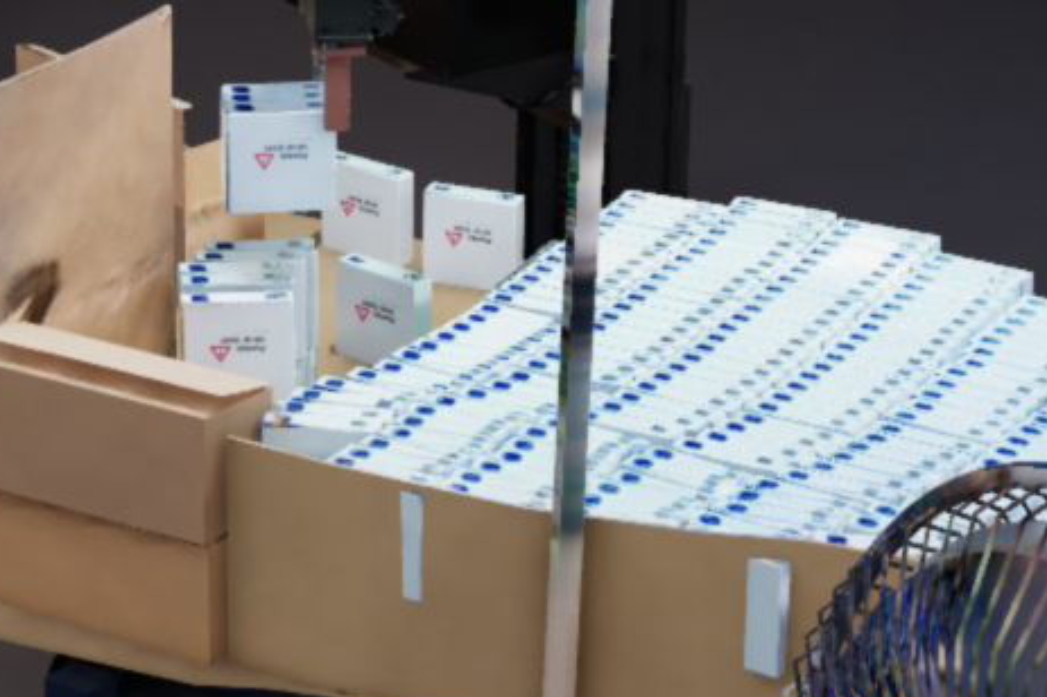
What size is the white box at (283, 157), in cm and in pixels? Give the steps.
Real size ≈ 8.7 cm
Endpoints: (223, 157), (334, 157)
Size in the image = 334 - 223 = 111 px
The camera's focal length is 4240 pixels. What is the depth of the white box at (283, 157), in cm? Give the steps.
Distance = focal length · real size / size in the image = 4240 · 8.7 / 111 = 332.3 cm
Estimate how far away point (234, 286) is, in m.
3.243
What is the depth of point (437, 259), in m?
3.677
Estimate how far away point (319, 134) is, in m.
3.298
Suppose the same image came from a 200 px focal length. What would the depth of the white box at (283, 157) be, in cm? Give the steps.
Distance = focal length · real size / size in the image = 200 · 8.7 / 111 = 15.7 cm
